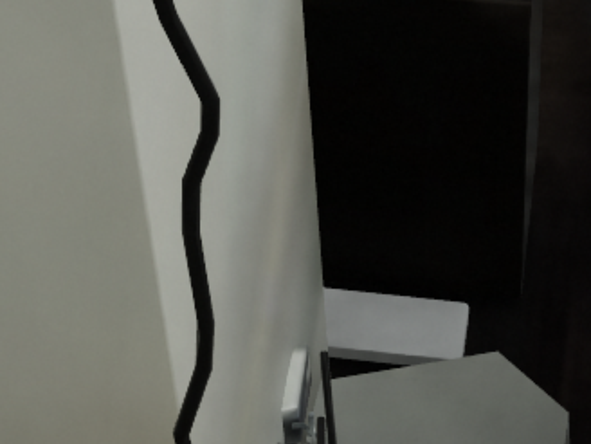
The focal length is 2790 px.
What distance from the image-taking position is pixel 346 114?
2.92 meters

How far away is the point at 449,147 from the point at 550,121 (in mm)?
396

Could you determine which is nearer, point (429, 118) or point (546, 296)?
point (429, 118)

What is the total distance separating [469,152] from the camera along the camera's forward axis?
2.94 m

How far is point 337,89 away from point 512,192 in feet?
0.78

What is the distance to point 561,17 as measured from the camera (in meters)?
3.40

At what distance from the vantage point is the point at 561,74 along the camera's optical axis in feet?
10.97

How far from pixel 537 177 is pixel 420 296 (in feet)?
0.71

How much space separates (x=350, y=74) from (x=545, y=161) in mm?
479

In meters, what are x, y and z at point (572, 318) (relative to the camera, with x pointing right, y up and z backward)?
(0.311, -0.108, -3.138)

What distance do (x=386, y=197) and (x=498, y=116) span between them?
0.20 m

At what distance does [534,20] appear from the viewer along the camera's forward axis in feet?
9.36

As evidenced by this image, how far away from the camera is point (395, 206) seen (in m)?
3.03

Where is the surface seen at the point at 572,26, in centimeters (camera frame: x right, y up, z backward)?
(33.6, 23.7, -338.9)

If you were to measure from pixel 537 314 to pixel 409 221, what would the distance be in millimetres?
203

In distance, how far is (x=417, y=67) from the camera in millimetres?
2837

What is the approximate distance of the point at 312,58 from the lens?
284.8 cm

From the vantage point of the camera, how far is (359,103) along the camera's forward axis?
2897 millimetres

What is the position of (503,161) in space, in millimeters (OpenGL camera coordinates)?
(220, 64, -2943)
